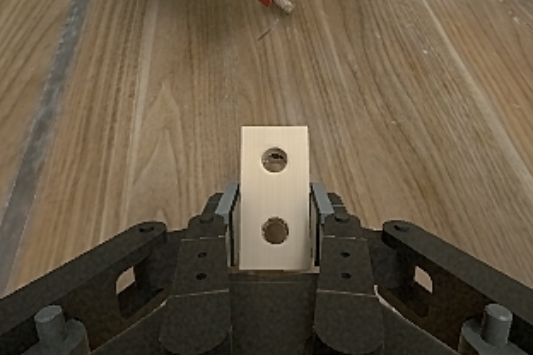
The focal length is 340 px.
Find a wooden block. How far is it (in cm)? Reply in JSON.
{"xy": [267, 205], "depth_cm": 14.2}
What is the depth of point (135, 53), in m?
0.33
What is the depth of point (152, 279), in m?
0.11
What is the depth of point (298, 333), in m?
0.07
